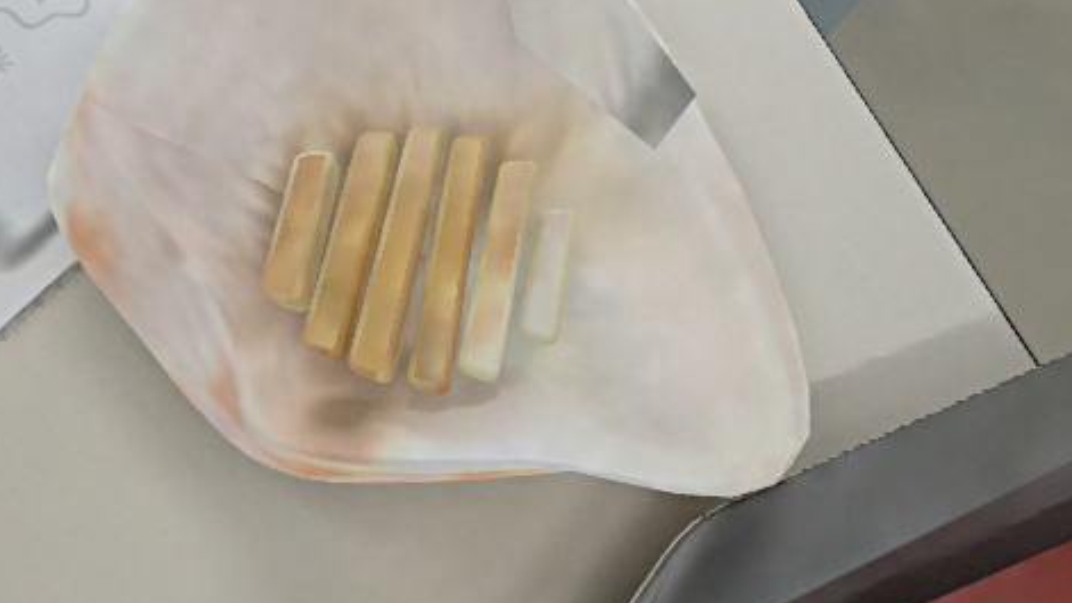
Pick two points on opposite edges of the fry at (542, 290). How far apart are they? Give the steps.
Real size ≈ 2.9 cm
Edges: (536, 341), (554, 209)
Size in pixels = √((554 - 536)² + (341 - 209)²) = 133 px
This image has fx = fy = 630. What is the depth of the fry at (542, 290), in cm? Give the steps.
Depth = focal length · real size / size in pixels = 630 · 2.9 / 133 = 13.7 cm
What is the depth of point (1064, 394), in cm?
16.1
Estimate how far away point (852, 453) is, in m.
0.15
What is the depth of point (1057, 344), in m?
0.43
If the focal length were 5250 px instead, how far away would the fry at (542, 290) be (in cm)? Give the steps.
Depth = focal length · real size / size in pixels = 5250 · 2.9 / 133 = 114.5 cm
